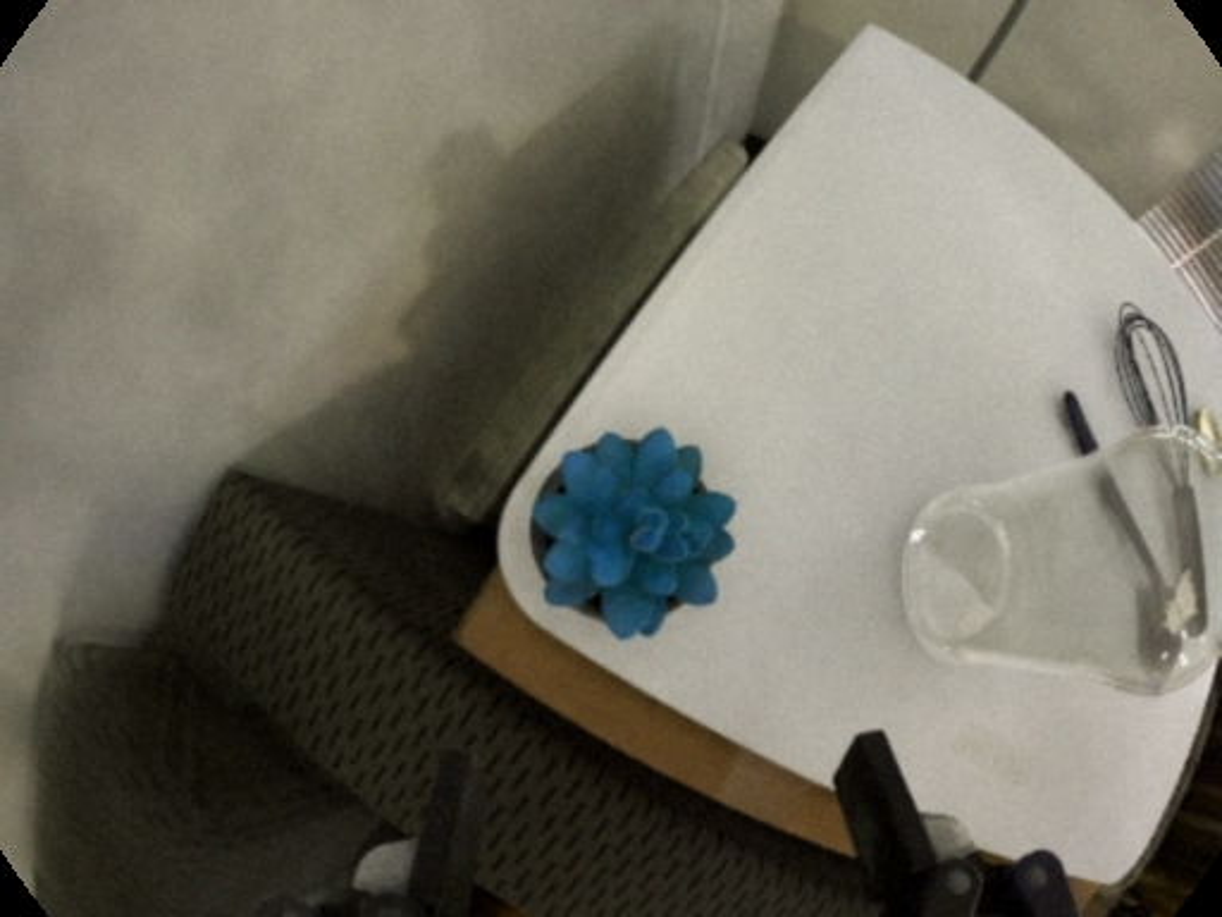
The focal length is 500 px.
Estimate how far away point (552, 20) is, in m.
0.285
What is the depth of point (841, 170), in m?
0.261
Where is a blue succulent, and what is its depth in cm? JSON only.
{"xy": [652, 545], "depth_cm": 13.4}
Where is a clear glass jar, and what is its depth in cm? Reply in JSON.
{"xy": [1146, 550], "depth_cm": 7.3}
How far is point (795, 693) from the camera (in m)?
0.195
